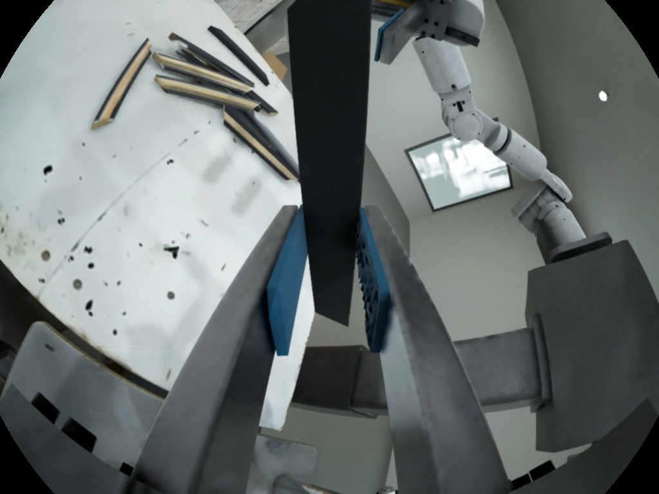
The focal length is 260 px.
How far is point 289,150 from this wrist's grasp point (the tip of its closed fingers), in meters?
0.373

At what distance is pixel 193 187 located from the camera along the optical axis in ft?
0.804

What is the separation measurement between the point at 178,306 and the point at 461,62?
19.40 inches

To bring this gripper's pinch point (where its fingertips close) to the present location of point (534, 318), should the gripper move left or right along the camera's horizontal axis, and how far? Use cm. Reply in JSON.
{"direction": "right", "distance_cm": 32.6}

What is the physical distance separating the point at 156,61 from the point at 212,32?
0.582 feet

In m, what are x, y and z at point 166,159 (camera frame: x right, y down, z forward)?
(-0.172, -0.093, 0.220)

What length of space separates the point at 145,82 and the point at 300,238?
308mm

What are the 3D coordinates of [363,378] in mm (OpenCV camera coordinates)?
(65, 247, 432)

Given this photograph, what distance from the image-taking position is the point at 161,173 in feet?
0.701

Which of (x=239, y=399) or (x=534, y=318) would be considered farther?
(x=534, y=318)

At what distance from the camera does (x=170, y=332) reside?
0.187 m

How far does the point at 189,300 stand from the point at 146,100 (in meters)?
0.229

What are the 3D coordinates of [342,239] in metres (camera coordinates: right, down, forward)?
(0.005, -0.003, 0.094)

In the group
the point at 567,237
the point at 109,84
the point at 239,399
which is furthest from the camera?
the point at 567,237

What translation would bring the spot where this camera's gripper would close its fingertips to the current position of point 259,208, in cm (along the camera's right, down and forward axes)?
(-9.3, -4.4, 22.9)

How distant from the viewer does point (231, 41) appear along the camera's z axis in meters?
0.336

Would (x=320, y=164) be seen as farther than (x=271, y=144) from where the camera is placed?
No

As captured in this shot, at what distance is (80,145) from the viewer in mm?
137

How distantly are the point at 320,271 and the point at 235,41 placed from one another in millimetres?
521

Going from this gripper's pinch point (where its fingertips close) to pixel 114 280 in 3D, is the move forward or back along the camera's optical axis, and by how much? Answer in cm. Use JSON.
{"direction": "forward", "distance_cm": 5.8}

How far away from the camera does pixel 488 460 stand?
1.6 cm

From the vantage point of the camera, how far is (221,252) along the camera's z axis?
259 mm

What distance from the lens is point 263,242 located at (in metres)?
0.064

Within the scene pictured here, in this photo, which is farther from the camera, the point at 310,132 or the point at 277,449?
the point at 277,449

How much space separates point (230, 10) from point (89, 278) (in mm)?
1145

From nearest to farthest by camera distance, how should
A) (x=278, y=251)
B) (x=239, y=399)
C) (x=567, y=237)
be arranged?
(x=239, y=399) → (x=278, y=251) → (x=567, y=237)

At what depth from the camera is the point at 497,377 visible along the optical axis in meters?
0.295
